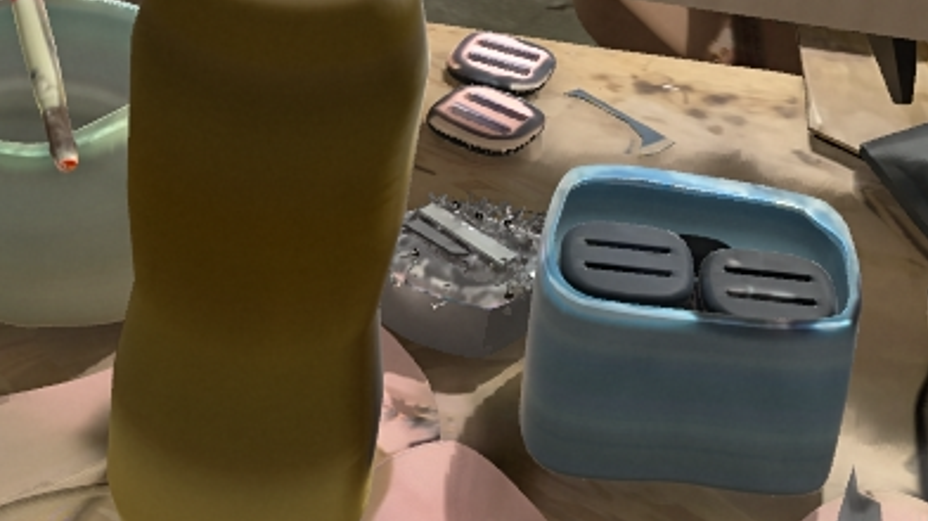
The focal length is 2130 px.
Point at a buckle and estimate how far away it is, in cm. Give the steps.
Position in the image: (462, 121)
Edges: (435, 104), (534, 137)
Size in pixels = √((534 - 435)² + (137 - 104)²) = 104 px
True size ≈ 4.5 cm
Depth = focal length × true size / size in pixels = 2130 × 4.5 / 104 = 92.2 cm
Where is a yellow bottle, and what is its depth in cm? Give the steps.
Position in the image: (287, 164)
Edges: (132, 249), (385, 285)
Size in pixels = √((385 - 132)² + (285 - 249)²) = 256 px
True size ≈ 7.4 cm
Depth = focal length × true size / size in pixels = 2130 × 7.4 / 256 = 61.6 cm
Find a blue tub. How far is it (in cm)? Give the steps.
Position in the image: (772, 377)
Edges: (530, 312), (854, 353)
Size in pixels = √((854 - 530)² + (353 - 312)²) = 327 px
True size ≈ 10.3 cm
Depth = focal length × true size / size in pixels = 2130 × 10.3 / 327 = 67.1 cm
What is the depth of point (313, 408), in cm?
62.5
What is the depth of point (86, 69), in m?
0.814
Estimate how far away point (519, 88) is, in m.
0.922
